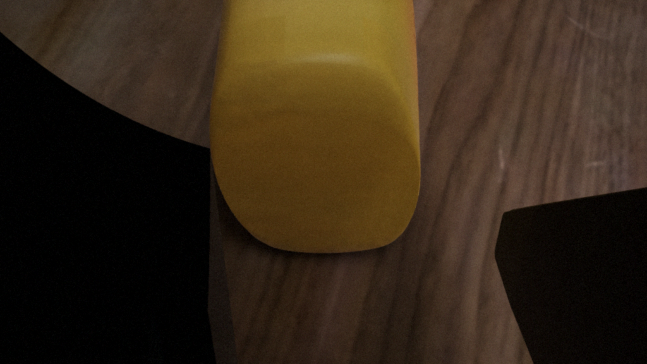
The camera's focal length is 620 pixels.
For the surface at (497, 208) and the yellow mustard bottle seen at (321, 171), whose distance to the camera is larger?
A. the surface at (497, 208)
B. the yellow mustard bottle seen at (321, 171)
A
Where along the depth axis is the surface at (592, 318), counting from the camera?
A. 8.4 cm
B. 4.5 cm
A
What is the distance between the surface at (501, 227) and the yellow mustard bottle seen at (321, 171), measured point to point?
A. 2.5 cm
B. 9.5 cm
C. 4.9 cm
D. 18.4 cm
C
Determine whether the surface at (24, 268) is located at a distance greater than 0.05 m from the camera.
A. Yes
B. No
B
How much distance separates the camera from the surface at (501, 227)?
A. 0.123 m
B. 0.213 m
A
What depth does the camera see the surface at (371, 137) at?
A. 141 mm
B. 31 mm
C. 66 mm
A
